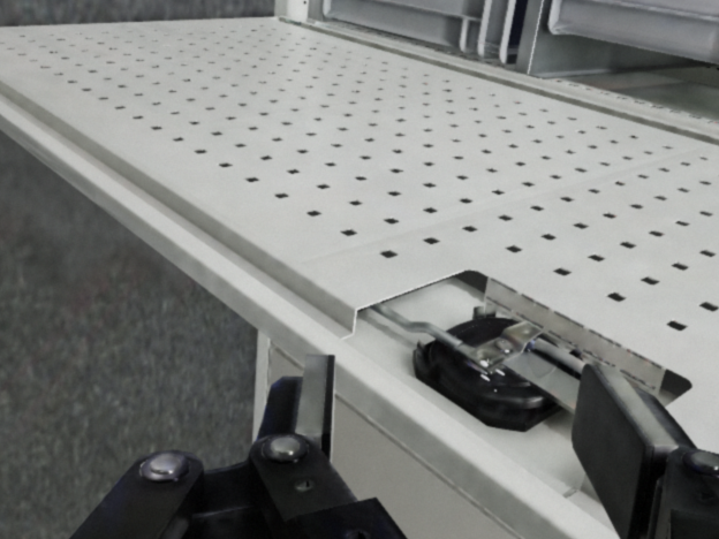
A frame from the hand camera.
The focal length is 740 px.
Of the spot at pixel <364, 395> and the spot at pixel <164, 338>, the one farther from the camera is the spot at pixel <164, 338>.
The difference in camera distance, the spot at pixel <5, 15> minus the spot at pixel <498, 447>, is 74.5cm.
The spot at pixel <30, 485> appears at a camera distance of 141.3cm.
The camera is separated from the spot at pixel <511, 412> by 33.9cm.
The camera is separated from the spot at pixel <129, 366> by 145.8cm.
